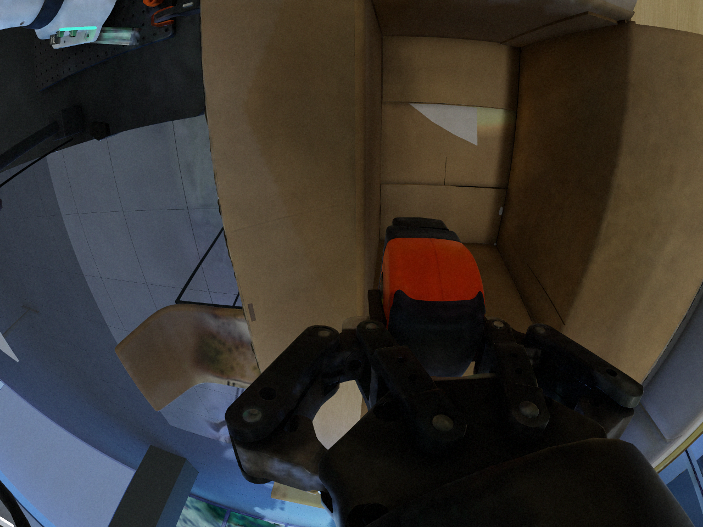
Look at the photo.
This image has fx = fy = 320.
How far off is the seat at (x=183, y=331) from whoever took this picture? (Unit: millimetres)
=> 1138 millimeters
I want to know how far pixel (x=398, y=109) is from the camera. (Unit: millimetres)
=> 427 millimeters
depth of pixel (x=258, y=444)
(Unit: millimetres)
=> 74 millimeters
